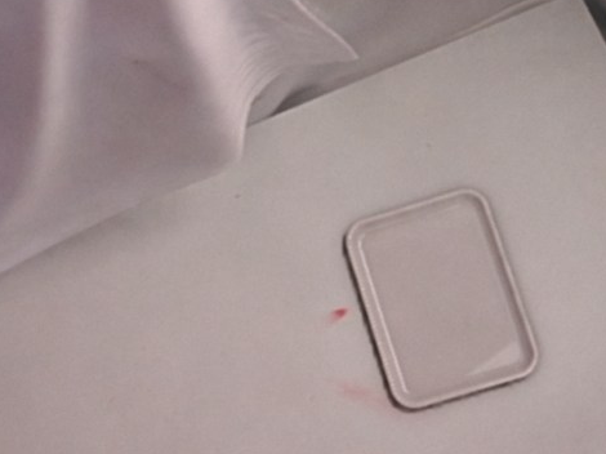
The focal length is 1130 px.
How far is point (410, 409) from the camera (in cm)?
146.7
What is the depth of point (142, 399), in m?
1.522
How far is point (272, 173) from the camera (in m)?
1.555
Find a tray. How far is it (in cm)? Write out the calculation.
Location: (433, 330)
Edge pixels: (412, 204), (470, 391)
Size in pixels = √((470 - 412)² + (391 - 204)²) = 196 px
Actual size ≈ 25.9 cm
Distance from the camera = focal length × actual size / size in pixels = 1130 × 25.9 / 196 = 149.3 cm
